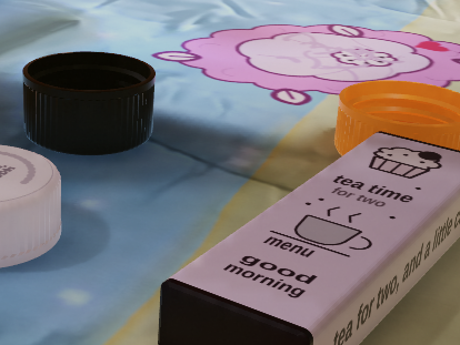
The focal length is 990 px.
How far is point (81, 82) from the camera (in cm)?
24.2
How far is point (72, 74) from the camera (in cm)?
24.1
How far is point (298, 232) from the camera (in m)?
0.160
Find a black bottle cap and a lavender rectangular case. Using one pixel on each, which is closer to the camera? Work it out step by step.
Black bottle cap: pixel (102, 115), depth ≈ 21.6 cm
Lavender rectangular case: pixel (247, 328), depth ≈ 13.8 cm
Depths: 13.8 < 21.6
Closer: lavender rectangular case
